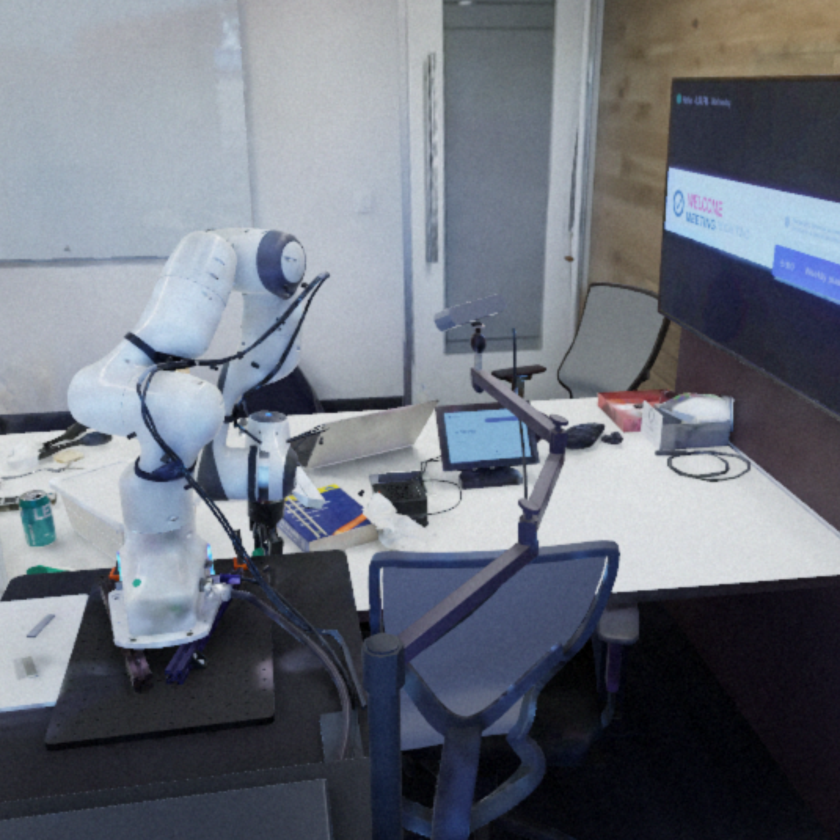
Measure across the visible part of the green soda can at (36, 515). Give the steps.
True size ≈ 13.2 cm
Opposite edges: (32, 489), (42, 547)
Apparent size = √((42 − 32)² + (547 − 489)²) = 59 px
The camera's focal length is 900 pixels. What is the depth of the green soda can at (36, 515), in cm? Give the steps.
Distance from the camera = focal length × true size / apparent size = 900 × 13.2 / 59 = 201.4 cm
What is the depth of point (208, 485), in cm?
161.4
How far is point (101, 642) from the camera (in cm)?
143.0
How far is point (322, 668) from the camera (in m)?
1.398
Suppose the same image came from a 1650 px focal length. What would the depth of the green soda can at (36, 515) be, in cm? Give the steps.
Distance from the camera = focal length × true size / apparent size = 1650 × 13.2 / 59 = 369.2 cm
